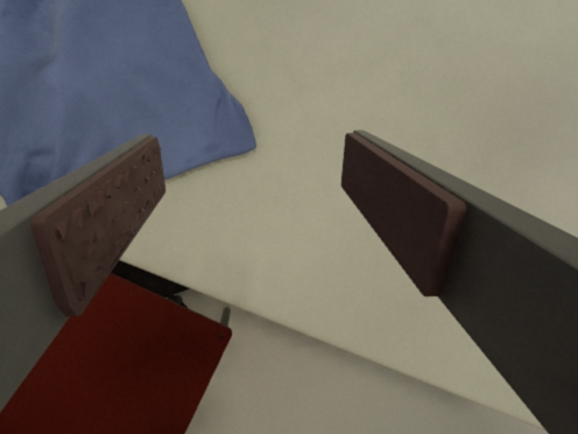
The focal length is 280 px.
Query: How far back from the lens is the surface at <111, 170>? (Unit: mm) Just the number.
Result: 58
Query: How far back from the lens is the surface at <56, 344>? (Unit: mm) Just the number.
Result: 574
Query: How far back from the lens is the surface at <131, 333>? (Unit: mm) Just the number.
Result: 594
